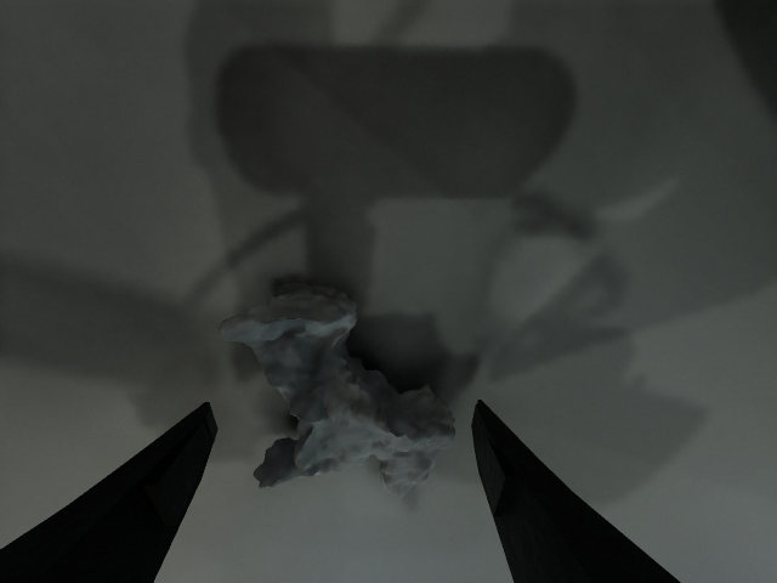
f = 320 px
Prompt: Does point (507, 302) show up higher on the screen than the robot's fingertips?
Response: Yes.

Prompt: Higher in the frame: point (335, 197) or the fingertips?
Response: Point (335, 197).

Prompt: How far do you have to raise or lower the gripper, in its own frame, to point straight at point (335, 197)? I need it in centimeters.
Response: Up: 6.9 centimeters.

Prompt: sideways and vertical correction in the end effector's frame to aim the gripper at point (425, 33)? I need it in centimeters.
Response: Right: 2.3 centimeters, up: 10.3 centimeters.

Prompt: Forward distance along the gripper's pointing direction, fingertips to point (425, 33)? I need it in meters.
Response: 0.010 meters.

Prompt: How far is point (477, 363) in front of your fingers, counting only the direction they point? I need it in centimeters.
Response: 0.9 centimeters.

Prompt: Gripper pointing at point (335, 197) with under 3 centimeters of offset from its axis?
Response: No.

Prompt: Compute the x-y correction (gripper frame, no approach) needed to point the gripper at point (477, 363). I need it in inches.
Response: Right: 1.8 inches, up: 0.5 inches.

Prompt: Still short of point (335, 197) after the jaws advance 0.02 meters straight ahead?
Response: No.

